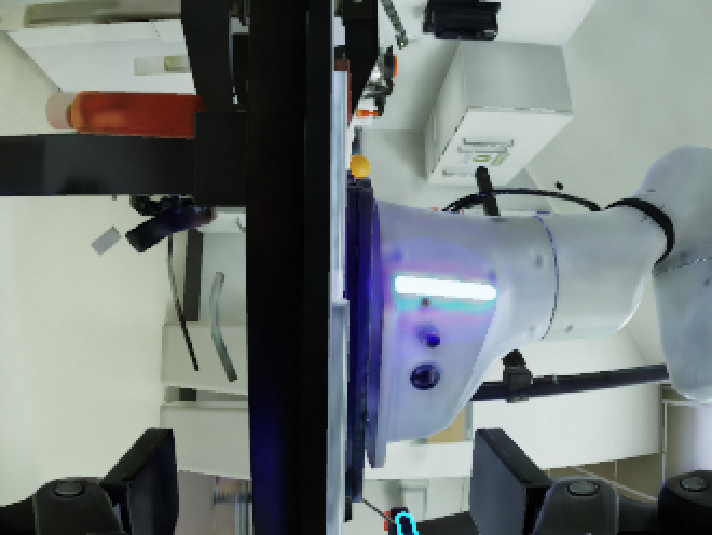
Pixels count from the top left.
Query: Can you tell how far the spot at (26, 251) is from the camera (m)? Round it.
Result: 1.3 meters
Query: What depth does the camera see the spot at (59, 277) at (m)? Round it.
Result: 1.5 meters
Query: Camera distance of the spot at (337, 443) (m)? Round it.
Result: 0.1 meters
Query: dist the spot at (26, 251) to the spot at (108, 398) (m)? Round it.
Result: 0.8 meters
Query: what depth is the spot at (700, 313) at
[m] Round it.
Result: 0.4 meters
